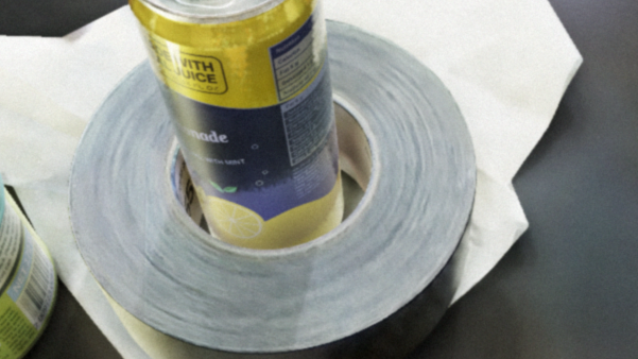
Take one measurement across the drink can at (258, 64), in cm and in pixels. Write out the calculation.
True size ≈ 5.4 cm
Endpoints: (158, 85), (327, 51)
Size in pixels = √((327 − 158)² + (85 − 51)²) = 172 px
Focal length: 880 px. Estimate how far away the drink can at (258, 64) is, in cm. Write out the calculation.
Depth = focal length × true size ÷ size in pixels = 880 × 5.4 ÷ 172 = 27.6 cm
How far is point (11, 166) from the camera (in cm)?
39.0
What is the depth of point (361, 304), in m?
0.305
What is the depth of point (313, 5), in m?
0.258
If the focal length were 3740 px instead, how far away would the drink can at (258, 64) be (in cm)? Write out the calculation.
Depth = focal length × true size ÷ size in pixels = 3740 × 5.4 ÷ 172 = 117.4 cm
